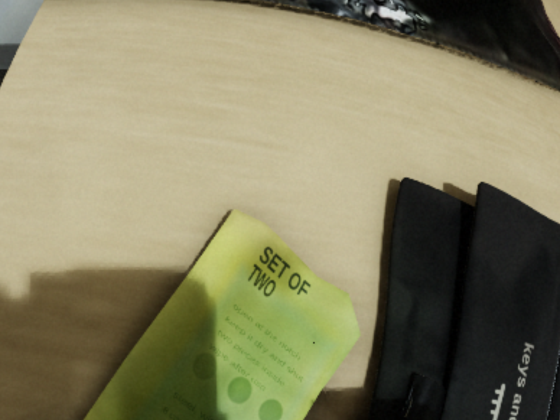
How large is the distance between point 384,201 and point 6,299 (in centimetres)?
15.1

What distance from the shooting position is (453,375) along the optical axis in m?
0.132

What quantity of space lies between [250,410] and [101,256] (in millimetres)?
73

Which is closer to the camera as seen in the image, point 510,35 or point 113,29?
point 113,29

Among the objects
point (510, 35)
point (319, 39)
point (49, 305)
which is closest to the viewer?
point (49, 305)

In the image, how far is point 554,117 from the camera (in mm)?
229

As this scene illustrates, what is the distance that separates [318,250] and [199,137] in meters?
0.063

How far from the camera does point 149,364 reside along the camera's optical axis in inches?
4.57

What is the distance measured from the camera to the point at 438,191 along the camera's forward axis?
0.163 metres

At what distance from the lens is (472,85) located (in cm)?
21.3

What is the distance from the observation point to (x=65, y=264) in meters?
0.128

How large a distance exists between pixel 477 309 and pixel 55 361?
15.3cm

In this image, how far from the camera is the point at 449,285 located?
5.89 inches

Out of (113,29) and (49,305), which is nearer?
(49,305)

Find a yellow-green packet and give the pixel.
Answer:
[248,335]

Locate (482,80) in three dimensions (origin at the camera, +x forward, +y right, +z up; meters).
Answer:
(0.218, 0.122, 0.078)

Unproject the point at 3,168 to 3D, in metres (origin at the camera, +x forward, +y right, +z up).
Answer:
(0.135, -0.106, 0.020)

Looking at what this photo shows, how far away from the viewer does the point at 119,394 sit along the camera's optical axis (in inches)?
4.35
